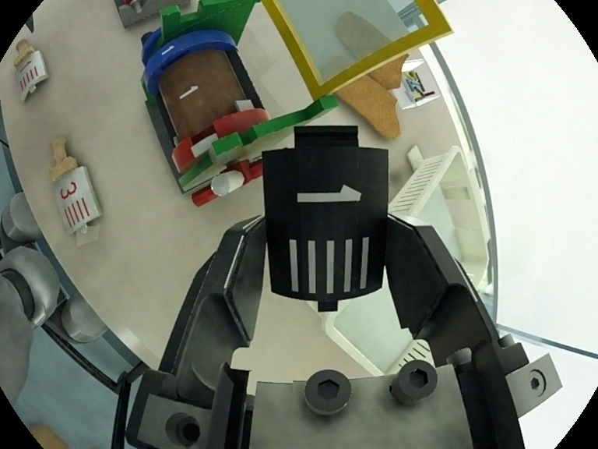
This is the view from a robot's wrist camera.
Q1. how far past the brown sock near 367,93 is the small clear box near 427,79, depth-wise
In centimeters, please.
A1. Approximately 6.0cm

Q2. Of the spot at pixel 163,212 and the spot at pixel 416,228, which one is farther from the camera?
A2. The spot at pixel 163,212

Q3. How far from the camera would you say the plate near 334,196 is? In centimeters, please.
A3. Approximately 8.2cm

Q4. I'd like to know how much farther the spot at pixel 374,122 is than the spot at pixel 303,111 from where the camera is. In centimeters, please.
A4. Approximately 19.0cm

